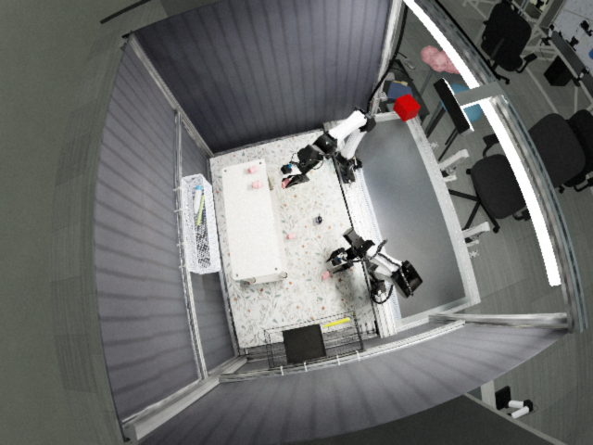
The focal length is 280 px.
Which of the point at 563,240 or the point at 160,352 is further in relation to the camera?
the point at 160,352

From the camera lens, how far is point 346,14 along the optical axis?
893 millimetres

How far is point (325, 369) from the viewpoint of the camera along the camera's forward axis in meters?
0.91

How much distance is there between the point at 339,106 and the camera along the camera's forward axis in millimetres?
1488

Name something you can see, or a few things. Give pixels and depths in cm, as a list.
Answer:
- black flat box [303, 339]: 106.0 cm
- white mesh basket [207, 187]: 112.9 cm
- white shelf [263, 250]: 110.3 cm

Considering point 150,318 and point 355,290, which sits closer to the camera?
point 150,318

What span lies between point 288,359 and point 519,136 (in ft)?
3.48

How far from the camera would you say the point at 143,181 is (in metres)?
0.83

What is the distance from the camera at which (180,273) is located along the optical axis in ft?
3.21

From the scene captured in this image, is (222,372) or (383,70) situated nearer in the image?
(222,372)

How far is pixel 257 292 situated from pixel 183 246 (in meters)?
0.52

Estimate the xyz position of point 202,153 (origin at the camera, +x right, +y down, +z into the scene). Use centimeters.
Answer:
(-55.8, -41.0, 158.9)

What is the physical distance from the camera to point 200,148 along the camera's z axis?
5.120 feet

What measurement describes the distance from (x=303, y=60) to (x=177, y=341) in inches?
47.75

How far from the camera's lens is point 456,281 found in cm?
133.8

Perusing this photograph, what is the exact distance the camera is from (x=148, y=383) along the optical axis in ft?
1.93

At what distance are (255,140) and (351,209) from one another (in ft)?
2.36

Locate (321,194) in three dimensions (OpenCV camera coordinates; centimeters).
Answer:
(13.2, -15.2, 151.8)
